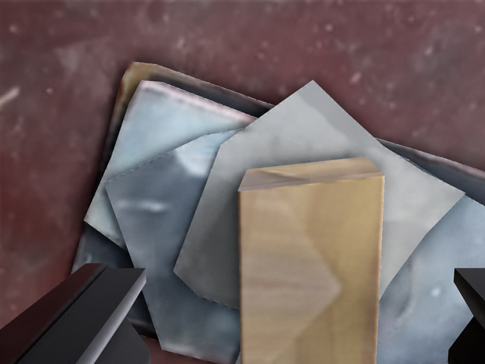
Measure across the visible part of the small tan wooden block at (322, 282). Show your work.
Real size: about 3.0 cm
Endpoints: (239, 284), (379, 281)
Size in the image = sqrt((379 - 239)^2 + (284 - 281)^2) = 140 px
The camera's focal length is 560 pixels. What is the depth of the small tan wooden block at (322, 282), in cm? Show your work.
Depth = focal length * real size / size in the image = 560 * 3.0 / 140 = 12.0 cm
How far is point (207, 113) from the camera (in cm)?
14.4
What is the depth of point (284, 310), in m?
0.120
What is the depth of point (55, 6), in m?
0.145
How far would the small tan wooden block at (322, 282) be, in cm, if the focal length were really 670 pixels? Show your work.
Depth = focal length * real size / size in the image = 670 * 3.0 / 140 = 14.4 cm
